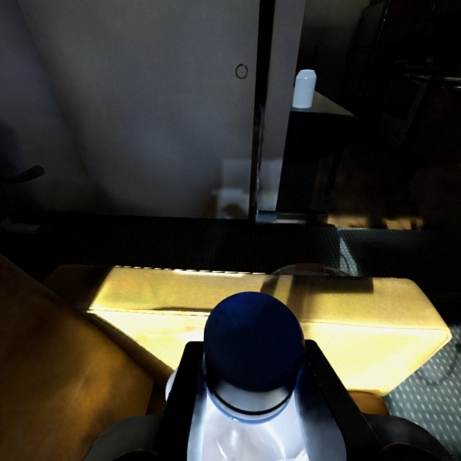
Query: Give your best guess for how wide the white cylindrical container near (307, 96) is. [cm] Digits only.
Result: 12.2
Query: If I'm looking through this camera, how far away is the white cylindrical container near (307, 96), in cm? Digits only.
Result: 143.9
